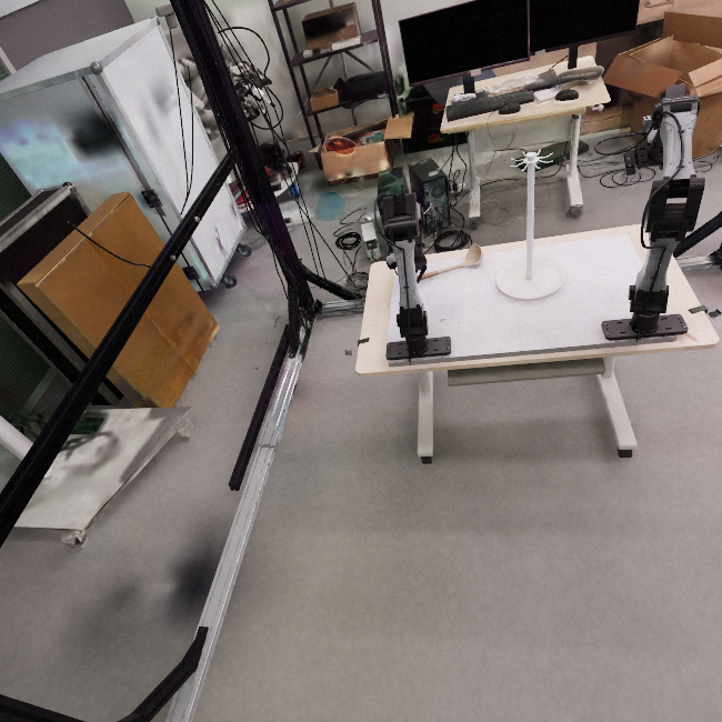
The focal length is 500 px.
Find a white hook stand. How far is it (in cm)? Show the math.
Position in the image: (545, 276)
Edges: (529, 152), (529, 300)
Apparent size = 300 - 152 = 148 px
Actual size ≈ 44.9 cm
Depth = focal length · actual size / apparent size = 500 · 44.9 / 148 = 151.7 cm
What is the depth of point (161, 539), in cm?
209.0
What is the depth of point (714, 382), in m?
1.927
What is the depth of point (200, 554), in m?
1.991
